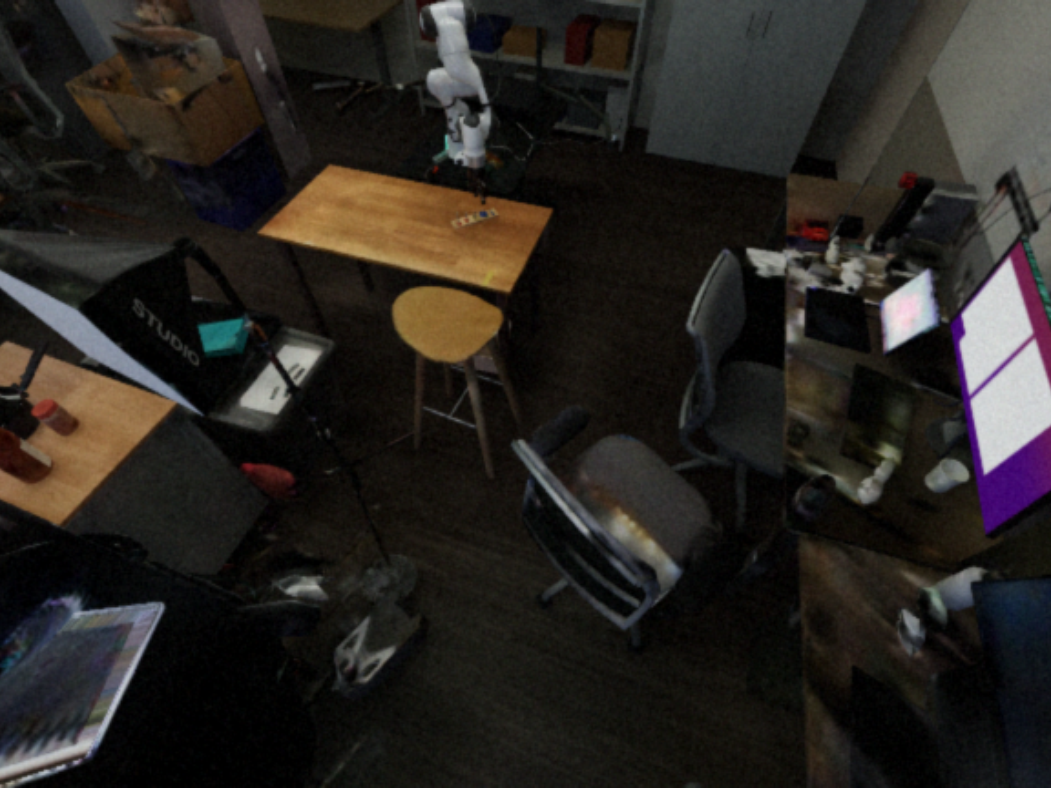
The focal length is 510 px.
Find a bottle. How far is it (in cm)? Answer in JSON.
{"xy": [22, 458], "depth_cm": 130.9}
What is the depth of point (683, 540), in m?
1.613
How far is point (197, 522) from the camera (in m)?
1.767
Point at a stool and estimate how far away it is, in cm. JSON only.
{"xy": [447, 327], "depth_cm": 189.7}
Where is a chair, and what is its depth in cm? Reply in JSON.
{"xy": [621, 502], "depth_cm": 170.3}
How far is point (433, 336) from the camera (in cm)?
187.2
